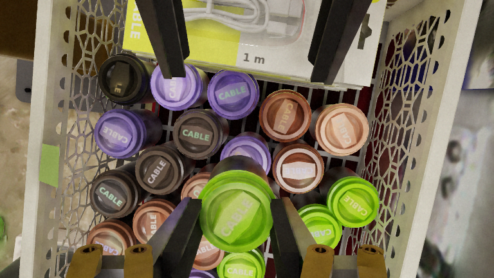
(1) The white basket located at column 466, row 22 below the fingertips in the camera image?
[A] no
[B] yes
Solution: [A] no
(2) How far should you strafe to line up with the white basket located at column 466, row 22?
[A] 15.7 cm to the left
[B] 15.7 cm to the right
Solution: [B] 15.7 cm to the right
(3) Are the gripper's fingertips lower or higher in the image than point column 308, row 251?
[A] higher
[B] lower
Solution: [A] higher
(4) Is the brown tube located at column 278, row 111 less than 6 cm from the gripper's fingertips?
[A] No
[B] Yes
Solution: [A] No
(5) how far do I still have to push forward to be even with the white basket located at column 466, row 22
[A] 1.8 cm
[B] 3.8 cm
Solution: [B] 3.8 cm
